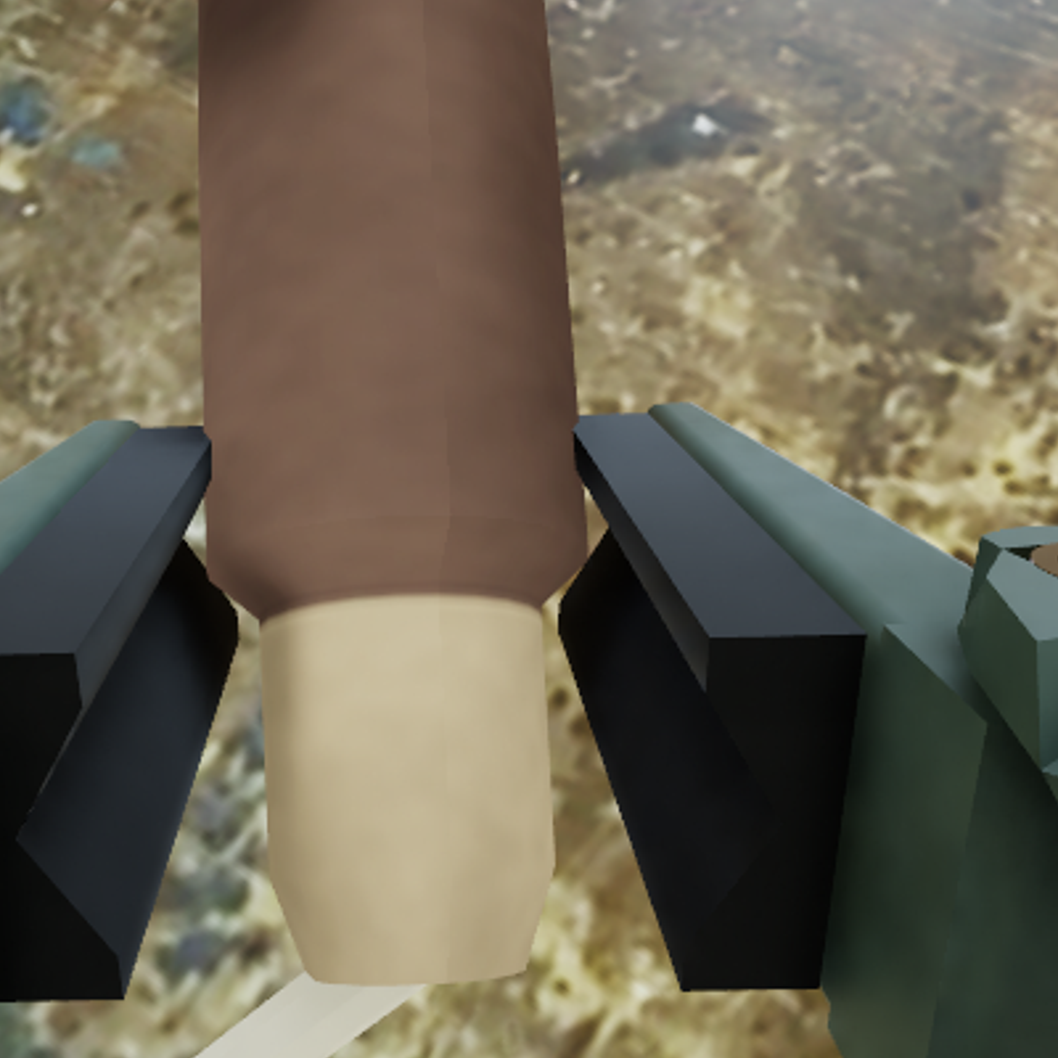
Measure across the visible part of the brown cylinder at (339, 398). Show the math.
Actual size: about 3.2 cm
Edge pixels: (204, 401), (576, 394)
Size in pixels = sqrt((576 - 204)^2 + (401 - 394)^2) = 372 px
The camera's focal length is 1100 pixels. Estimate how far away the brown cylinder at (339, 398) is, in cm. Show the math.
Distance = focal length * actual size / size in pixels = 1100 * 3.2 / 372 = 9.5 cm
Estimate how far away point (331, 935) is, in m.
0.084
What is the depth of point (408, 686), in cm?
8.4
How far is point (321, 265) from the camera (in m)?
0.088
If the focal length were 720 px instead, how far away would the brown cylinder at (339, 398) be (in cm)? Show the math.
Distance = focal length * actual size / size in pixels = 720 * 3.2 / 372 = 6.2 cm
